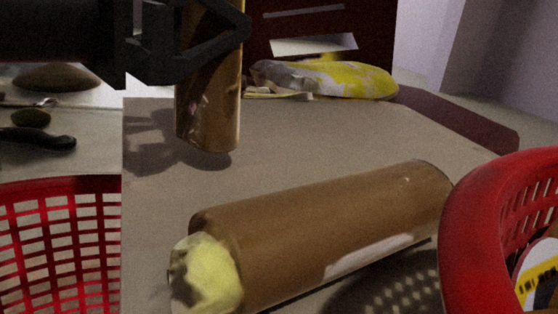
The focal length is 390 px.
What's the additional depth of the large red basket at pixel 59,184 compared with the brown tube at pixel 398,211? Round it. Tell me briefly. Roughly 0.25m.
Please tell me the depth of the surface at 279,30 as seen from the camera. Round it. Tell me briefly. 0.71m, roughly.
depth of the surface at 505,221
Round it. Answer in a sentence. The depth is 0.14m.
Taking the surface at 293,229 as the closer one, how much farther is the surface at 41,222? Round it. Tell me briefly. 0.28m farther.
